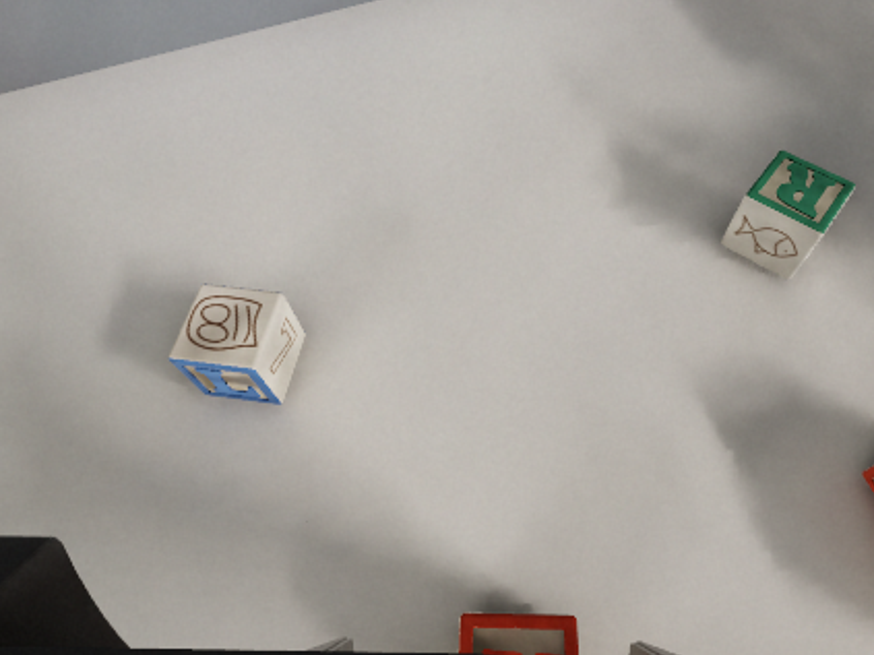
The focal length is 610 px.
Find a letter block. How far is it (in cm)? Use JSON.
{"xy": [234, 341], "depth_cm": 19.8}
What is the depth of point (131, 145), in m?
0.29
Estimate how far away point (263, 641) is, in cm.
18.1
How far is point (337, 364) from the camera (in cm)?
22.7
